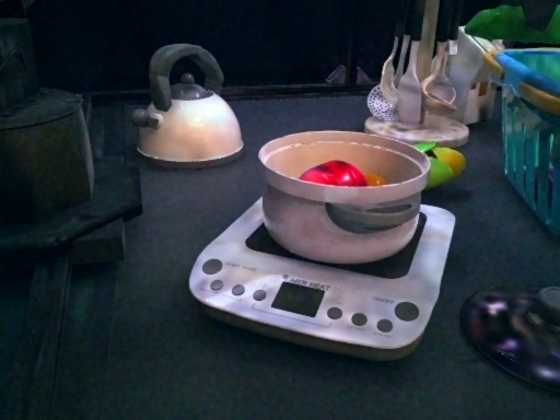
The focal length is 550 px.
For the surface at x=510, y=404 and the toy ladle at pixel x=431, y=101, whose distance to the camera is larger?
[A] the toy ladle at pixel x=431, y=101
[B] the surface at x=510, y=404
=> [A]
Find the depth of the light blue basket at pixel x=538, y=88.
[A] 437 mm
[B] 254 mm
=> [A]
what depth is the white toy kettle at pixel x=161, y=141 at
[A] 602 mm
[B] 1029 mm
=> [A]
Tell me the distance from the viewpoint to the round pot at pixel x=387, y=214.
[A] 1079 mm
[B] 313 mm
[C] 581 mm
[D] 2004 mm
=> [B]
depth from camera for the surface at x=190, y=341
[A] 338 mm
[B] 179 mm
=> [A]
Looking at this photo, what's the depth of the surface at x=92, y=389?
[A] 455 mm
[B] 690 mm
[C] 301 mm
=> [C]
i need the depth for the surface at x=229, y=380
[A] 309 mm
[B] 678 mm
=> [A]
